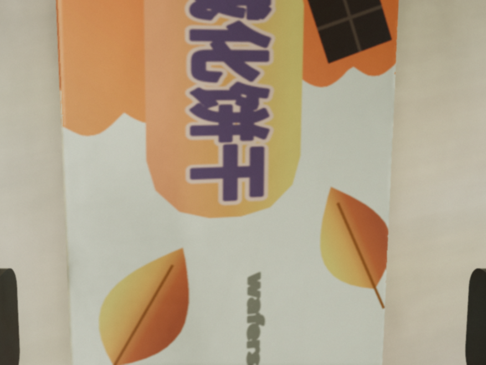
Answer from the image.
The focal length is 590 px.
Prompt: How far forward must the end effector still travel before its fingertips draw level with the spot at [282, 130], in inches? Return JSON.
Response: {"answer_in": 1.4}

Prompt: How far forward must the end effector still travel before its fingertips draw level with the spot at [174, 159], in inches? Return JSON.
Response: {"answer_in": 1.1}

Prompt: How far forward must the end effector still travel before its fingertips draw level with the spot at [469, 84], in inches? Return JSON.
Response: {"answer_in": 4.2}

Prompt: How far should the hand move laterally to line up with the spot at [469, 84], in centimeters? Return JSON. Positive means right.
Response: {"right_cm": 8.9}

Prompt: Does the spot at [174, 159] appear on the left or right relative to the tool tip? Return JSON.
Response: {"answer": "left"}

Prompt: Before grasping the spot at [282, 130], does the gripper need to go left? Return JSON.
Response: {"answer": false}

